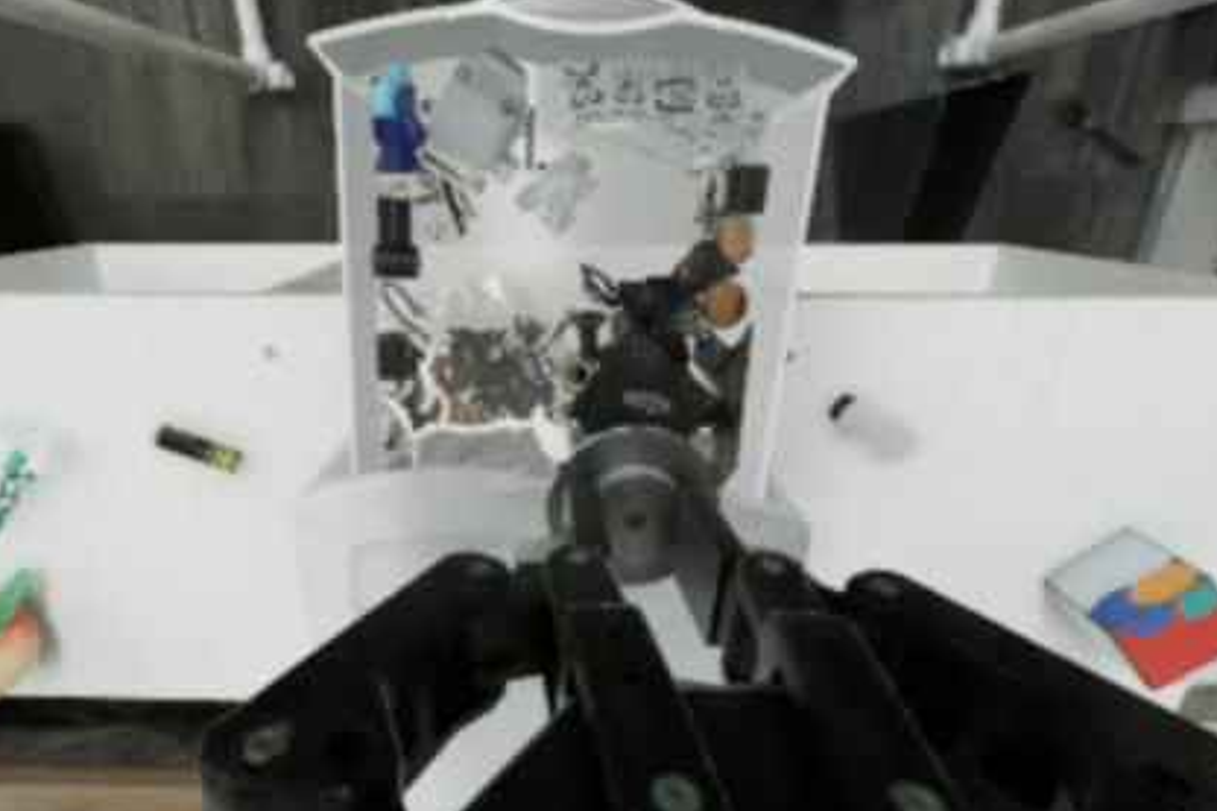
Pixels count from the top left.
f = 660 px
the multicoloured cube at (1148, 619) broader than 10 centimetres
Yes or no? no
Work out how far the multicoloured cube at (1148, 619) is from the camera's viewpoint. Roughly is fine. 0.37 metres
